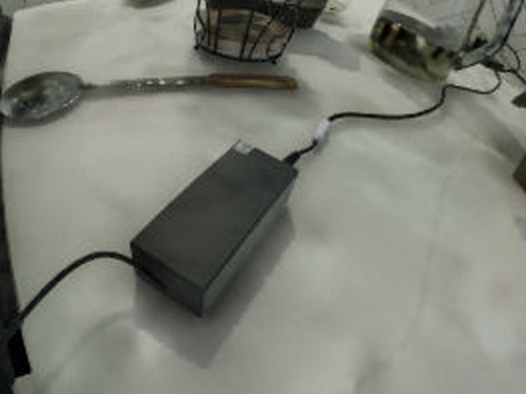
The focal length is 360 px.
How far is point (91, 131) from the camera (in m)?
0.249
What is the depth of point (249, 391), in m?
0.168
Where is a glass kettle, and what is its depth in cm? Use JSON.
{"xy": [427, 13], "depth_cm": 41.7}
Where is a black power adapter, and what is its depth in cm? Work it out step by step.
Location: (203, 213)
Edge pixels: (178, 194), (251, 248)
Span in pixels = √((251 − 178)² + (248 − 194)²) = 91 px
Actual span ≈ 5.1 cm
Depth = focal length × actual span ÷ span in pixels = 360 × 5.1 ÷ 91 = 20.2 cm
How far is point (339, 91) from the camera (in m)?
0.389
